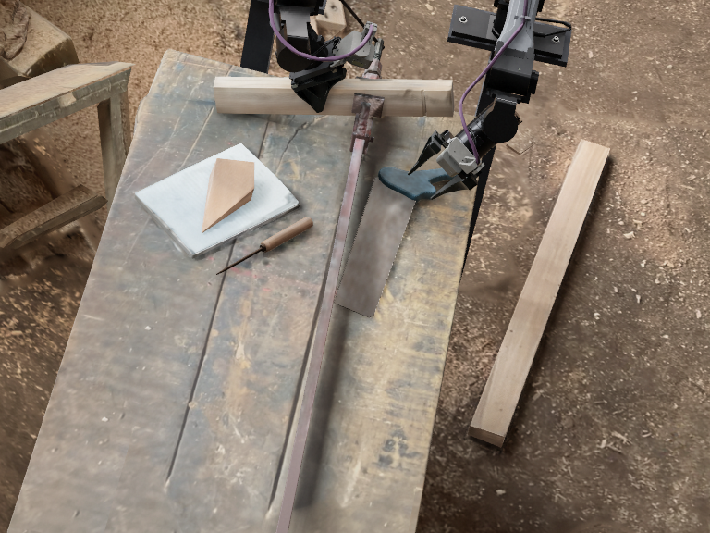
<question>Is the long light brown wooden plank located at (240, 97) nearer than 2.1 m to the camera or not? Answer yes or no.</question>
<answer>no</answer>
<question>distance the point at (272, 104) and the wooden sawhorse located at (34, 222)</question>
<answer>0.64 m</answer>
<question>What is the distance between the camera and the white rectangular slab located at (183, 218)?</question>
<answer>4.40 m</answer>
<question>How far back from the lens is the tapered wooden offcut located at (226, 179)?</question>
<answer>4.44 m</answer>
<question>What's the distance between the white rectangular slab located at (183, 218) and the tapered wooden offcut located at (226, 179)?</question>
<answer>0.11 m</answer>
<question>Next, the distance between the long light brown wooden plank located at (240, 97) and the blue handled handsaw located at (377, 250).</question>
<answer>0.39 m</answer>
